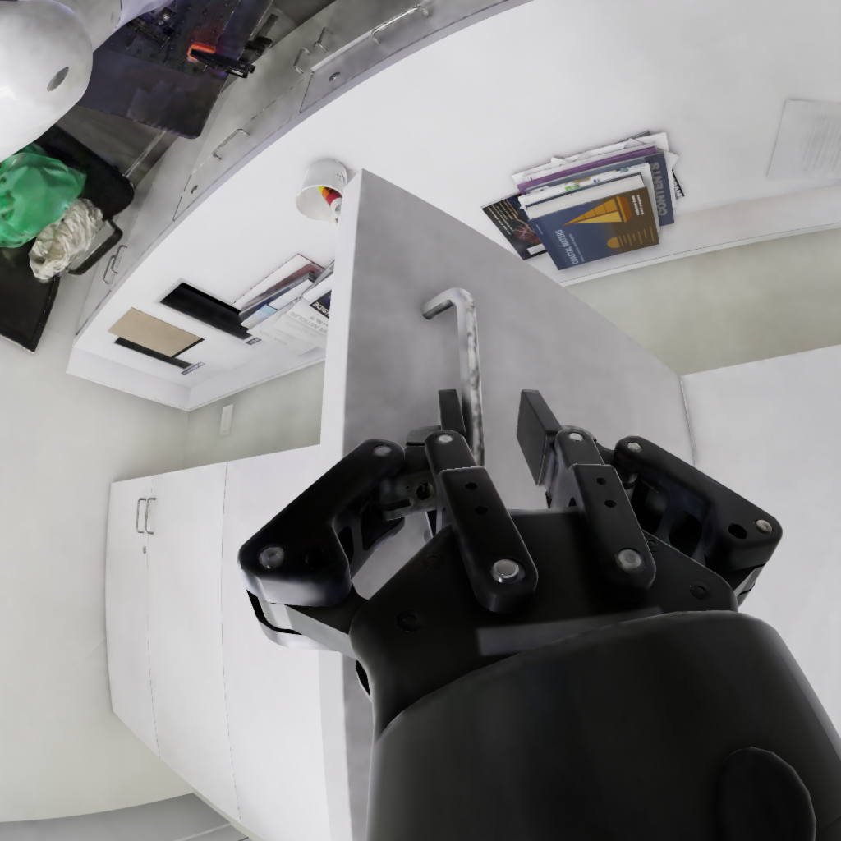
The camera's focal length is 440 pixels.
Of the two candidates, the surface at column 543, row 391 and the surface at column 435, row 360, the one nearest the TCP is the surface at column 435, row 360.
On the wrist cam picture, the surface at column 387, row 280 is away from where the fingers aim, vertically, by 5 centimeters up.
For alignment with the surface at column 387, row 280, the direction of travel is left.
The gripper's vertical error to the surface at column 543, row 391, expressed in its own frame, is 2 centimeters down.
